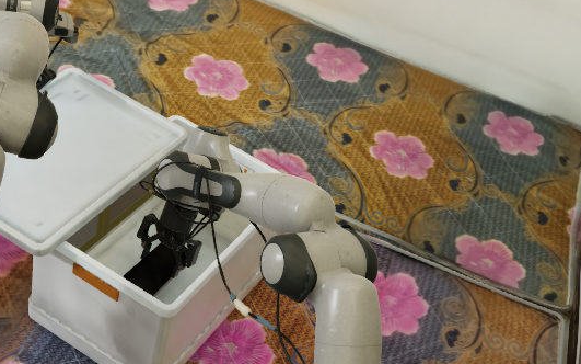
The z-distance from the camera to the surface at [9, 91] is one hundred forty-five centimetres.
Out of the surface at [47, 70] and the surface at [290, 183], the one further from the camera is the surface at [47, 70].
Along the camera's viewing axis, the surface at [318, 298] is one hundred forty-three centimetres out.
